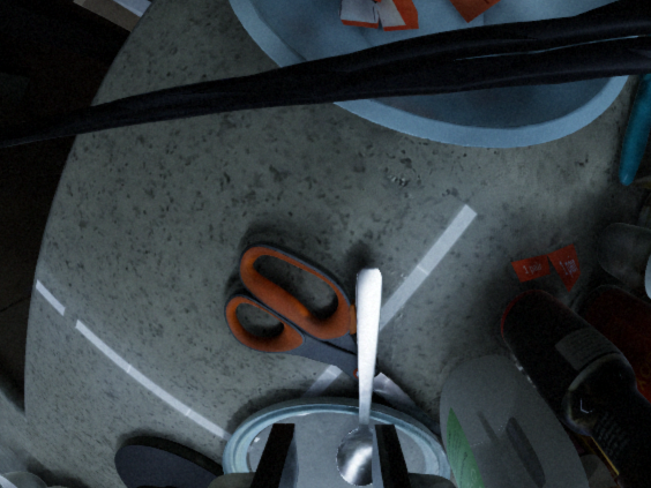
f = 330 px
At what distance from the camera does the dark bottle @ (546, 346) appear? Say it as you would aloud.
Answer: One hundred forty millimetres.
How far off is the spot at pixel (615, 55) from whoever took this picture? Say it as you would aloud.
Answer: Twenty-nine millimetres.
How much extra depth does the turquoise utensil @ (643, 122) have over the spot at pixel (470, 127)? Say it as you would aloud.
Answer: Forty-six millimetres.
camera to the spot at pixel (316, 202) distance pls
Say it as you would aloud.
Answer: One hundred ninety-one millimetres.
